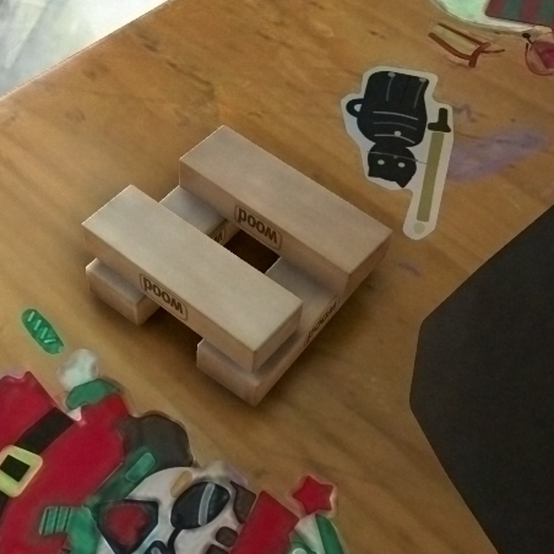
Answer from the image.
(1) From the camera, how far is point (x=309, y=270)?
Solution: 258 millimeters
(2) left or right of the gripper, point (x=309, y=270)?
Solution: right
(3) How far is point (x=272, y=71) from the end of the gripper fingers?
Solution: 278 millimeters
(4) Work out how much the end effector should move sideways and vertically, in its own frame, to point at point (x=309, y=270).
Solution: right by 46 millimeters, then down by 49 millimeters
